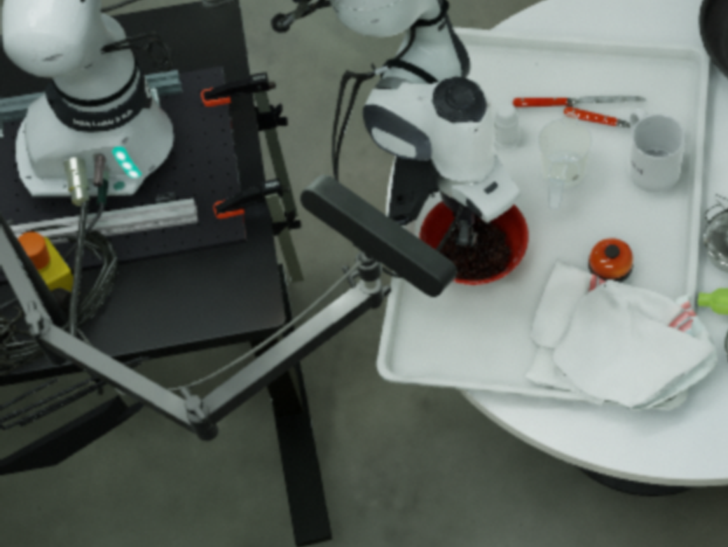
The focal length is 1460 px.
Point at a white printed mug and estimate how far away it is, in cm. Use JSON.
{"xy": [655, 152], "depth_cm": 227.2}
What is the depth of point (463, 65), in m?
1.970
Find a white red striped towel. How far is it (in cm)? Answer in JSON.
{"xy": [638, 369], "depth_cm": 205.3}
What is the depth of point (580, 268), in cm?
219.8
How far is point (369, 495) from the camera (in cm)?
284.4
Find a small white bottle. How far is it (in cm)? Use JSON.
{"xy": [505, 121], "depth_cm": 224.6}
